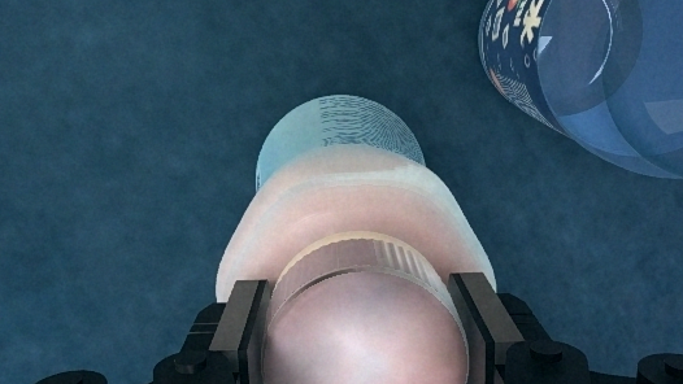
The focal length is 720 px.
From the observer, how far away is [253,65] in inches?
12.98

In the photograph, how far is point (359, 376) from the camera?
0.136 metres

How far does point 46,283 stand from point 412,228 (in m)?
0.260

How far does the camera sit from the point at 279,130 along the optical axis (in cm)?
27.1

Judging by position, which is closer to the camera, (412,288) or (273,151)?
(412,288)

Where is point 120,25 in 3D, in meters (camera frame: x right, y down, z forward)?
(-0.101, -0.076, 0.325)

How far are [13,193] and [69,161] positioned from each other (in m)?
0.033

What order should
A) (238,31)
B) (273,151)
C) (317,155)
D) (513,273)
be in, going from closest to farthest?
(317,155) < (273,151) < (238,31) < (513,273)

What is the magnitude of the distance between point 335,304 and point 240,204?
218 millimetres

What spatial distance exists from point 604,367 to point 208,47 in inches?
9.80

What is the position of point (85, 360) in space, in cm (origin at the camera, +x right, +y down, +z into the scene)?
(-13.1, 8.6, 36.5)

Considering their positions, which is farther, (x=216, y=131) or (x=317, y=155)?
(x=216, y=131)

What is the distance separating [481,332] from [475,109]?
22.2cm

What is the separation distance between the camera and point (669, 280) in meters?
0.356

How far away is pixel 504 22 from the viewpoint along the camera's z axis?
0.264 m

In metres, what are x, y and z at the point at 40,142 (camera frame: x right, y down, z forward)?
(-0.142, -0.024, 0.337)

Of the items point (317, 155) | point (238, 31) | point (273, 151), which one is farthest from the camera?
point (238, 31)

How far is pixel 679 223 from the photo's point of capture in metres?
0.349

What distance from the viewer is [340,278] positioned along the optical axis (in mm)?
132

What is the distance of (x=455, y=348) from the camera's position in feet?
0.444

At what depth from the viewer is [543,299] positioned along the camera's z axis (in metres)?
0.358

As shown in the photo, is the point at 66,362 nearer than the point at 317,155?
No

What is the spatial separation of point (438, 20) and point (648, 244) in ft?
0.484
